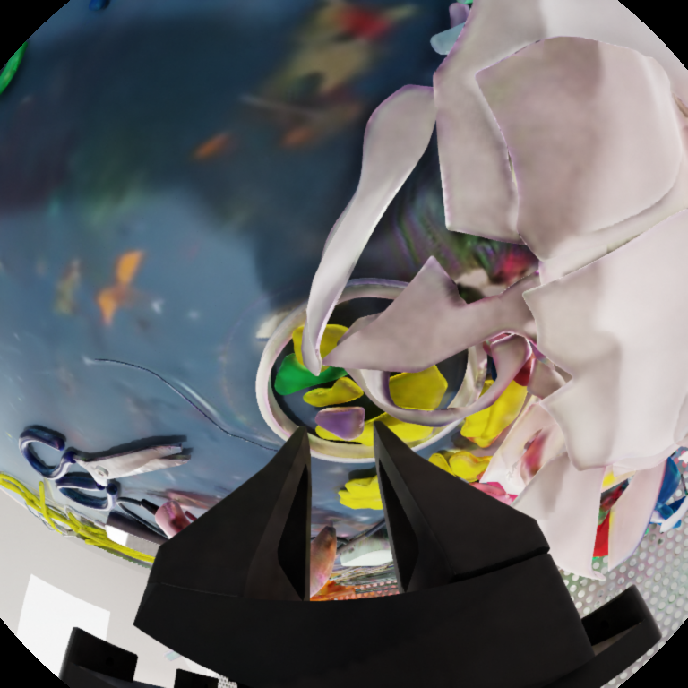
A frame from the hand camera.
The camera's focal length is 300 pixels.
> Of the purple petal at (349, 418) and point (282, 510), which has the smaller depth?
Point (282, 510) is closer.
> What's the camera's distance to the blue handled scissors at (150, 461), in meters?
Its depth is about 0.14 m.
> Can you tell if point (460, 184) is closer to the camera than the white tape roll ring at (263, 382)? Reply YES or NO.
YES.
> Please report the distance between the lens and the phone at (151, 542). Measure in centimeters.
About 20 cm from the camera.
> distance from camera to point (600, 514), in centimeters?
15 cm.
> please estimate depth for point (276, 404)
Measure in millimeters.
123 mm from the camera.
